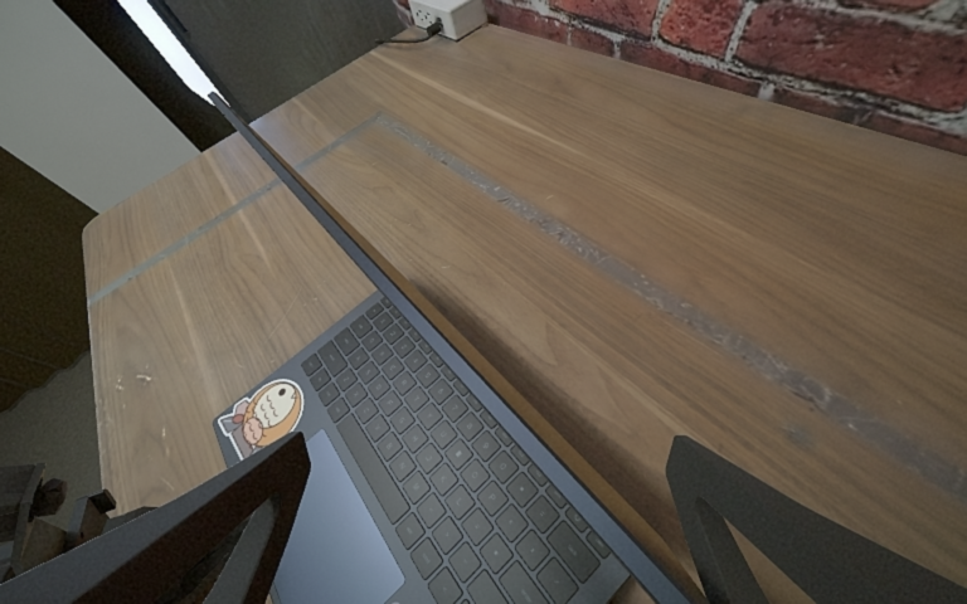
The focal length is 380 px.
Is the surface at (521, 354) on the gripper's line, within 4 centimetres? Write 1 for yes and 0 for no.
0
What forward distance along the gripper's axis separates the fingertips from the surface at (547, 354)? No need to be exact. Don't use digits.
nineteen centimetres
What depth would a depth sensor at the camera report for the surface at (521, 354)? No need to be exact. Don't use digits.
thirty-two centimetres
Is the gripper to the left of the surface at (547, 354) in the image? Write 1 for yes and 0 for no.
1
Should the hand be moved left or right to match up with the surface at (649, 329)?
right
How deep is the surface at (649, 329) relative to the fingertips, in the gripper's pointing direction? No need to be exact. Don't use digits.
nineteen centimetres
